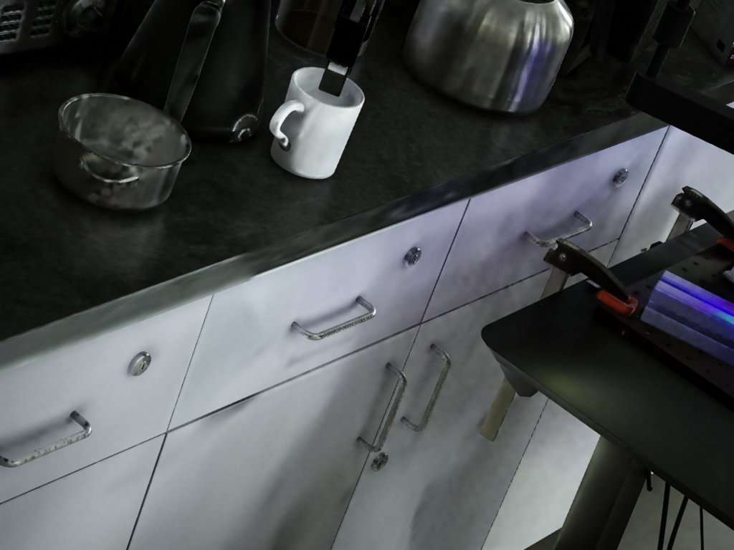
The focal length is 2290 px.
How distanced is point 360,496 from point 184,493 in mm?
384

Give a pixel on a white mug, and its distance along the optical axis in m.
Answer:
[306, 112], 2.146 m

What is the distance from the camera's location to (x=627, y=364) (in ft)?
7.620

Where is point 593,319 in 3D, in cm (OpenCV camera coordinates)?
(23.4, 4.6, 237.7)

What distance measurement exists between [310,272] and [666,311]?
1.362ft

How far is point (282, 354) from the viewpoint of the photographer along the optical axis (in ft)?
7.301

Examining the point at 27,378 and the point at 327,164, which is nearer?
the point at 27,378

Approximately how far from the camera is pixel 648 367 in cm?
232.9

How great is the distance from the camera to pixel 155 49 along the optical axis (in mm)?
2154

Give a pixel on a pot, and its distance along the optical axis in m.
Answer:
(159,148), 2.089 m

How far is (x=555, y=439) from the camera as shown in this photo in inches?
116.64

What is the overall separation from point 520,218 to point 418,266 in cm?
17.7

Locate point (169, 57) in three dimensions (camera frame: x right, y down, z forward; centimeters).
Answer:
(-18.5, -20.4, 214.7)

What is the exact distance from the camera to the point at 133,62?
2.174 meters

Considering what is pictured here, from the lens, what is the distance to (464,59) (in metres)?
2.388

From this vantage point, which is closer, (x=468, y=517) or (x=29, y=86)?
(x=29, y=86)

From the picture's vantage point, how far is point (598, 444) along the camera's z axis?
2.572 metres

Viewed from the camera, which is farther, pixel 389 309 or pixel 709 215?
pixel 709 215

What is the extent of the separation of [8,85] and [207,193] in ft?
0.727
